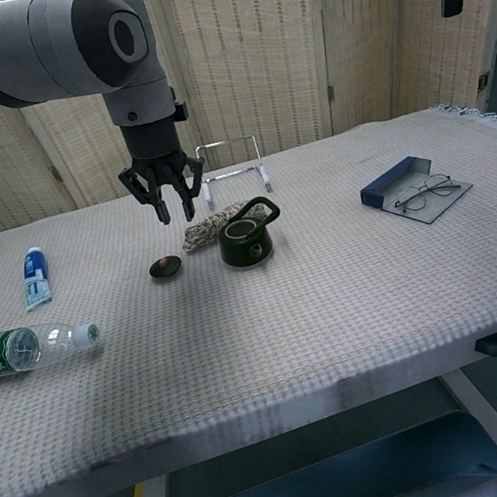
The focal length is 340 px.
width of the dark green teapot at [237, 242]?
I'd say 5 in.
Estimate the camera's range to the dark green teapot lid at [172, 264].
The camera is 25 in from the dark green teapot lid at [172, 264].
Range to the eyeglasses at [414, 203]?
Close to 25 in.
